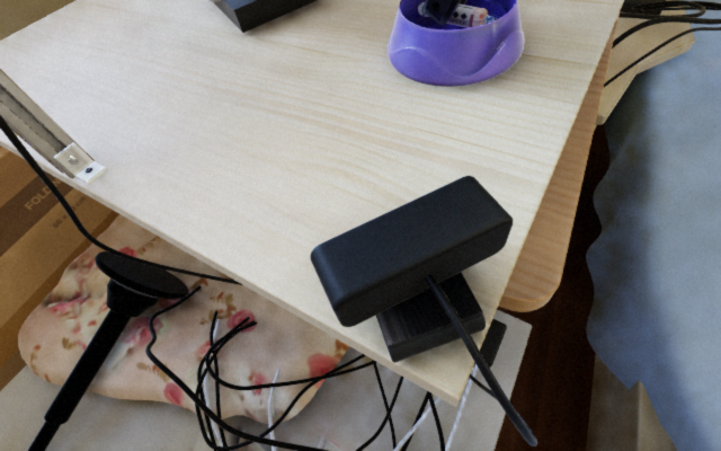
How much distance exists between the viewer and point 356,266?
137mm

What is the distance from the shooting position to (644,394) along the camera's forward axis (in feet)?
1.292

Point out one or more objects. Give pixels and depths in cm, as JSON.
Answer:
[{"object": "black stand", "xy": [126, 276], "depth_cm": 39.8}, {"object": "webcam", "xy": [389, 267], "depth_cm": 13.4}]

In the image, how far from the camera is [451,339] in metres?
0.152

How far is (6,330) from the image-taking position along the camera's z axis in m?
0.667

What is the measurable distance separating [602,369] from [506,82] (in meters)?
0.463

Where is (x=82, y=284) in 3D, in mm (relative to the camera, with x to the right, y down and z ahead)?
(-387, 82, 506)

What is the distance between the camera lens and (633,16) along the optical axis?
18.89 inches

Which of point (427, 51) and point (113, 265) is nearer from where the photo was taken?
point (427, 51)

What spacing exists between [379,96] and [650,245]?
0.395 m

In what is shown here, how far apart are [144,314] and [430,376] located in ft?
1.426

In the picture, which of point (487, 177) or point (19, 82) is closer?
point (487, 177)

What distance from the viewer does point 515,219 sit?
0.193m

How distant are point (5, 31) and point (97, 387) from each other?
0.591 metres

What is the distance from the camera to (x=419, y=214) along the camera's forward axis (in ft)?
0.479

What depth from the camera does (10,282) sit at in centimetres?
65.3

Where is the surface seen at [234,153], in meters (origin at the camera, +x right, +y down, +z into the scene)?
(-0.088, -0.050, 0.256)

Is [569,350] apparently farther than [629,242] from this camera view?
Yes
